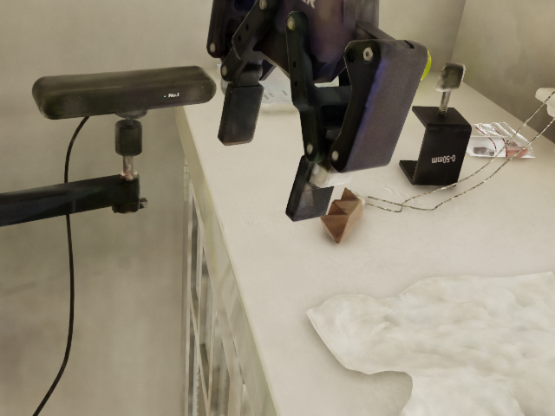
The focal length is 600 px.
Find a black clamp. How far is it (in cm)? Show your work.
Position in the image: (440, 163)
Endpoints: (426, 185), (455, 62)
Size in pixels = sqrt((455 - 426)^2 + (185 - 62)^2) = 126 px
Actual size ≈ 12.7 cm
Depth = focal length * actual size / size in pixels = 600 * 12.7 / 126 = 60.5 cm
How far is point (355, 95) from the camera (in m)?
0.245
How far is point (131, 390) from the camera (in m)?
1.205
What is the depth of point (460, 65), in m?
0.586
